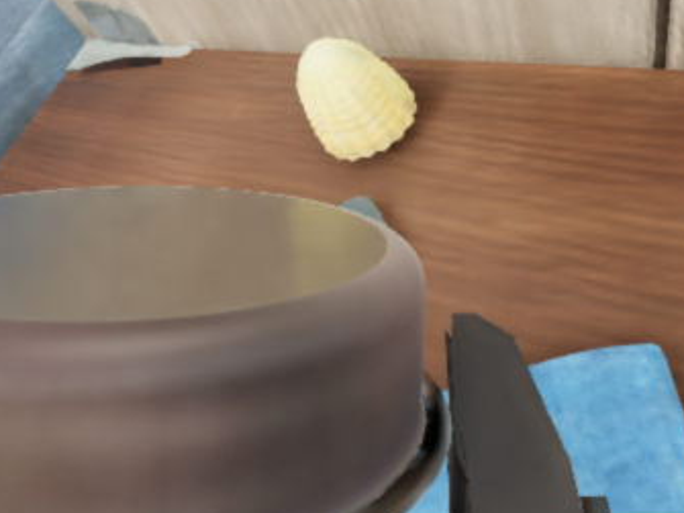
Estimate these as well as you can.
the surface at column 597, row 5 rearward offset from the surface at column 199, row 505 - 13.4 centimetres
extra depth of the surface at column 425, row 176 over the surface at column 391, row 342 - 15.5 centimetres
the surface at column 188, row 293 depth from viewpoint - 9.9 centimetres
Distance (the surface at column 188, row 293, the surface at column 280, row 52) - 26.1 centimetres
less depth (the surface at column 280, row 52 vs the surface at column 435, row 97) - the surface at column 435, row 97
